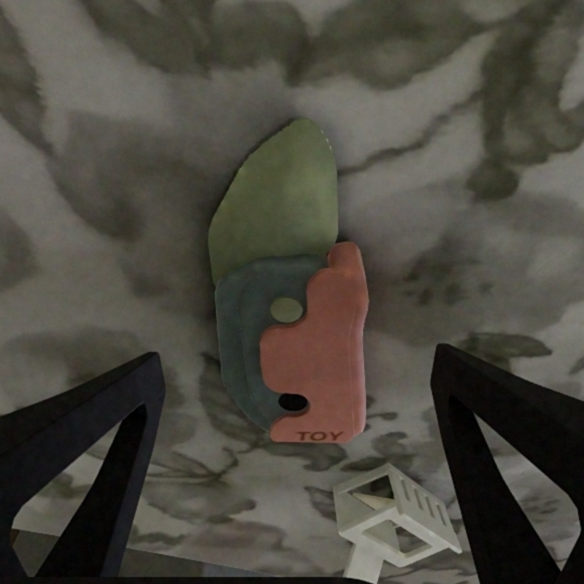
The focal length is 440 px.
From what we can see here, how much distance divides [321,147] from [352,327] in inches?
1.91

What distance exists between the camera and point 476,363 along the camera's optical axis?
0.10 m

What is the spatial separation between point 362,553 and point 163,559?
308 mm

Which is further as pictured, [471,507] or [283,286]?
[283,286]

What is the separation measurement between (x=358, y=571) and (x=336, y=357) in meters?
0.12

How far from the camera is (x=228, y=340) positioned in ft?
0.43

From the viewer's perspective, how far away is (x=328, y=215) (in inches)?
4.22

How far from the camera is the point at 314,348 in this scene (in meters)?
0.12

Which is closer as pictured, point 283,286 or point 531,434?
point 531,434

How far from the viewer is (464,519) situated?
9.8 cm

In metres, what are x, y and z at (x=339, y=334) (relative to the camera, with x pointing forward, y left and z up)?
(0.121, -0.013, -0.012)

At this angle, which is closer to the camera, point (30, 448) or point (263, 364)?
point (30, 448)

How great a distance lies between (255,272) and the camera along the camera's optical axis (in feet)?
0.37

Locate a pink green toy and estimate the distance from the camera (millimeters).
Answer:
(306, 285), 114 millimeters

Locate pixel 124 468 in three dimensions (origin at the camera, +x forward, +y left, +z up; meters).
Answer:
(0.102, 0.039, -0.041)

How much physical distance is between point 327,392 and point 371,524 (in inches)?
3.29

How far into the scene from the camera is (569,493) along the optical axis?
0.06 meters

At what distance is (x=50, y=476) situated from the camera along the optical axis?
2.82 inches
